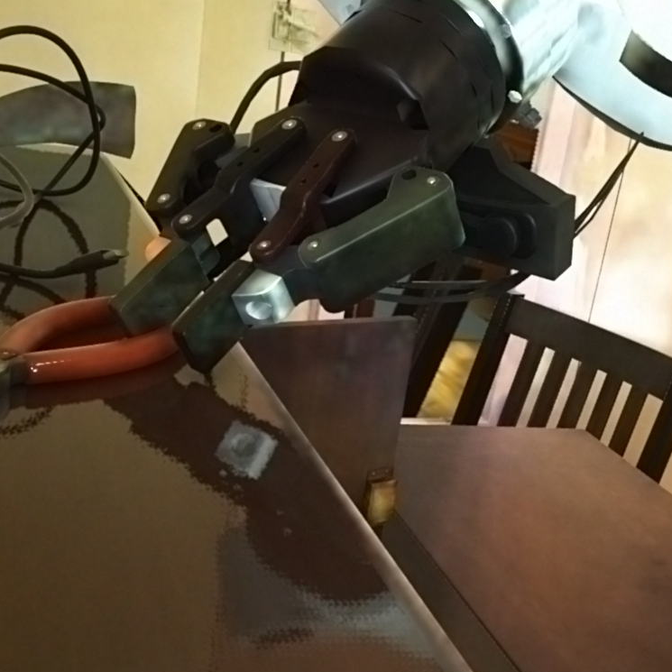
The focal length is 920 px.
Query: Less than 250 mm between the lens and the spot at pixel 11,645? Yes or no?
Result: Yes.
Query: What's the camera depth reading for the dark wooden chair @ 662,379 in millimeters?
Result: 1215 mm.
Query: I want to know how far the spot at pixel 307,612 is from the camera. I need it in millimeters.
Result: 196 mm.
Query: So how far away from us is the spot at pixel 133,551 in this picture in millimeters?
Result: 211 mm.
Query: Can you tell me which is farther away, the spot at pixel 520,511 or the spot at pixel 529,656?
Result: The spot at pixel 520,511.
